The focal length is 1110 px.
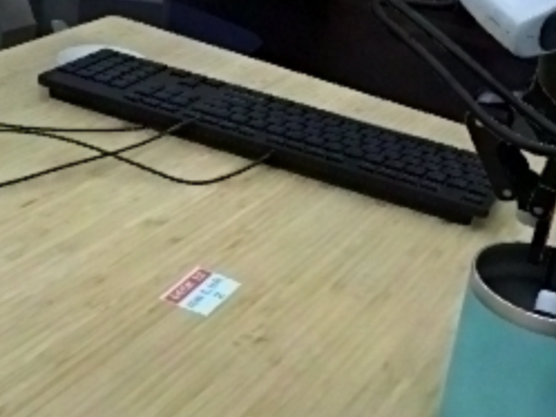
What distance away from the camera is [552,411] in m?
0.616

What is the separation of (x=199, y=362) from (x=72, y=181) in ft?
0.847

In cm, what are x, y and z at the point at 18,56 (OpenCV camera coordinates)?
(-26.8, -15.8, 114.3)

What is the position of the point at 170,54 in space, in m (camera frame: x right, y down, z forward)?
(-0.118, -0.170, 1.212)

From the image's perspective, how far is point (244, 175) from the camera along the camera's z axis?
0.964 metres

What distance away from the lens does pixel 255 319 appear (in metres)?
0.764

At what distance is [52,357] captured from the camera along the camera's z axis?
695 millimetres

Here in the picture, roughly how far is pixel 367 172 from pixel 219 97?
0.615 ft

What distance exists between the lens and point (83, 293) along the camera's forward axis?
30.09 inches

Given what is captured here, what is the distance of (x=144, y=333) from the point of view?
0.732 m

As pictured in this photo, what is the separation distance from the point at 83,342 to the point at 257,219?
222mm

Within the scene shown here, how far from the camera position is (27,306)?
74.1 cm

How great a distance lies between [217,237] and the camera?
0.859 m
